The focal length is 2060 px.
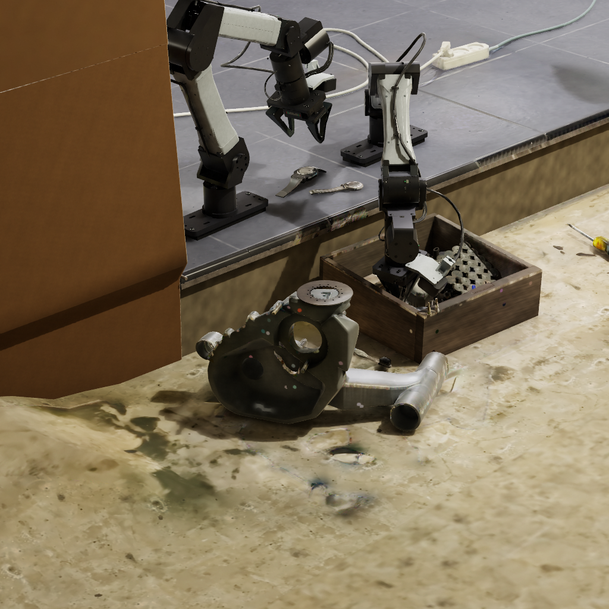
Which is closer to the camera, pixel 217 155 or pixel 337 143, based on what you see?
pixel 217 155

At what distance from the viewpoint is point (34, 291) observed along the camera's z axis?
3.483 m

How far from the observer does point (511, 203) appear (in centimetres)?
428.2

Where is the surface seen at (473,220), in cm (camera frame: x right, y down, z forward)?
(34.6, -17.3, 422.0)

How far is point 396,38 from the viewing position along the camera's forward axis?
4870 mm

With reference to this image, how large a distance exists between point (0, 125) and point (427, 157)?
1.128 meters

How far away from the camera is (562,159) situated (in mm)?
4343

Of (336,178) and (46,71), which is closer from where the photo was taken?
(46,71)

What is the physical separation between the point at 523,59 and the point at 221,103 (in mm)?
1111

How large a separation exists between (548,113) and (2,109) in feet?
4.767

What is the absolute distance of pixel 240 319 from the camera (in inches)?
152.69

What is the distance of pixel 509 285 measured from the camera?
3.837 meters

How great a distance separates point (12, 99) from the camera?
3338 millimetres

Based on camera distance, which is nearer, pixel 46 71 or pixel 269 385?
pixel 46 71

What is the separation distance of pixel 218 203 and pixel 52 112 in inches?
22.57

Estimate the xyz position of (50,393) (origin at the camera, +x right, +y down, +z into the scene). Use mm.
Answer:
(-448, 157, 3629)

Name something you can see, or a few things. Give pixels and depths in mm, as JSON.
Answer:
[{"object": "dark round sprocket", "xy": [345, 292], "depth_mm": 3495}, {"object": "wristwatch", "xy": [305, 175], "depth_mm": 4082}, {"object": "grey mechanical casting", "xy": [237, 372], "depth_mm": 3635}, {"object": "white power strip", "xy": [465, 52], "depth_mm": 4695}]

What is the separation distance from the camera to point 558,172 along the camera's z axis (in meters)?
4.347
